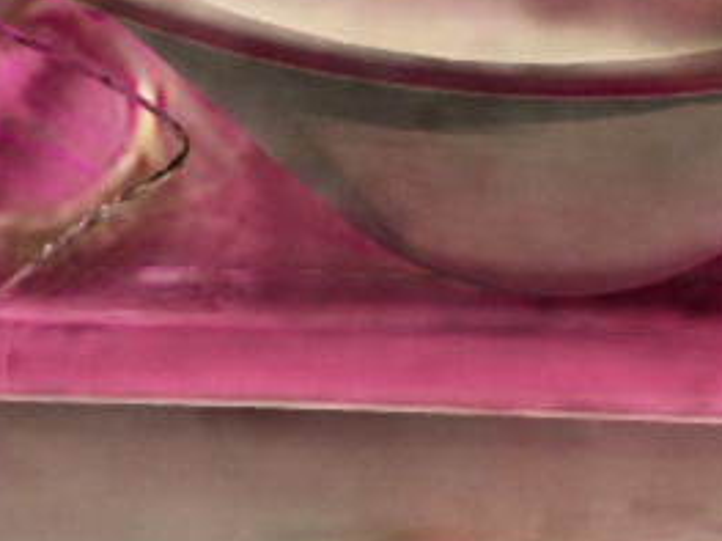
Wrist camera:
Give me the direct distance from pixel 575,234 to pixel 262,355. (in cm)
3 cm
How much distance separates the camera from pixel 575,234 in cm?
10 cm
depth from camera for pixel 682,152
(in cm)
7 cm
How far apart are pixel 682,152 and pixel 253,226 in real space, point to point in cm?
7 cm
Which of pixel 210,113 and pixel 127,377 is at the front, depth-wise?
Pixel 127,377
What's the z-distance of pixel 591,292 from the camera in cm?
13 cm
